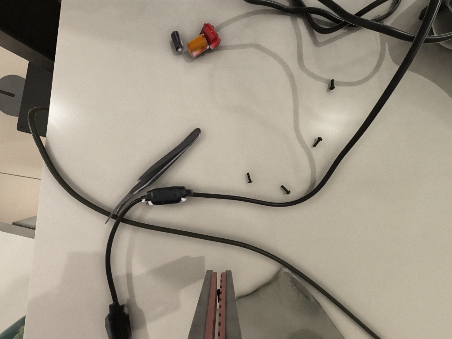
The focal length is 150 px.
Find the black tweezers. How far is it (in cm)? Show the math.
Location: (187, 141)
Opposite edges: (112, 211), (200, 129)
Size in pixels = √((200 - 112)² + (211 - 129)²) = 120 px
True size ≈ 9.8 cm
Depth = focal length · true size / size in pixels = 150 · 9.8 / 120 = 12.2 cm
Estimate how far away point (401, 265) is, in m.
0.13
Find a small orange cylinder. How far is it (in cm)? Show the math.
Location: (199, 44)
Opposite edges: (188, 50), (206, 39)
Size in pixels = √((206 - 188)² + (50 - 39)²) = 21 px
True size ≈ 1.6 cm
Depth = focal length · true size / size in pixels = 150 · 1.6 / 21 = 11.4 cm
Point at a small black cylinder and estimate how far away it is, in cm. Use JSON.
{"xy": [177, 39], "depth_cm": 12.0}
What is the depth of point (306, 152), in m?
0.13
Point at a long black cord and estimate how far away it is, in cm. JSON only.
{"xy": [232, 241], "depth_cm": 12.9}
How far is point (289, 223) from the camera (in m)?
0.13
